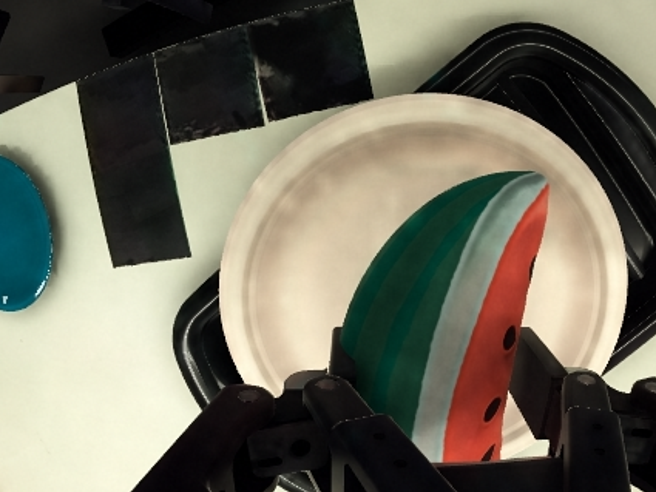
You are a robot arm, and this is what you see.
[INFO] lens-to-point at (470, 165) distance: 196 millimetres
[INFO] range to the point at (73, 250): 269 millimetres
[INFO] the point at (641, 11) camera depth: 194 millimetres
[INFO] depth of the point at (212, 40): 230 millimetres
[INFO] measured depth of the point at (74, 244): 268 millimetres
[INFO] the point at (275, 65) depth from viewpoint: 229 millimetres
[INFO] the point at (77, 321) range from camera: 280 millimetres
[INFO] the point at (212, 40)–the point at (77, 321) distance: 179 millimetres
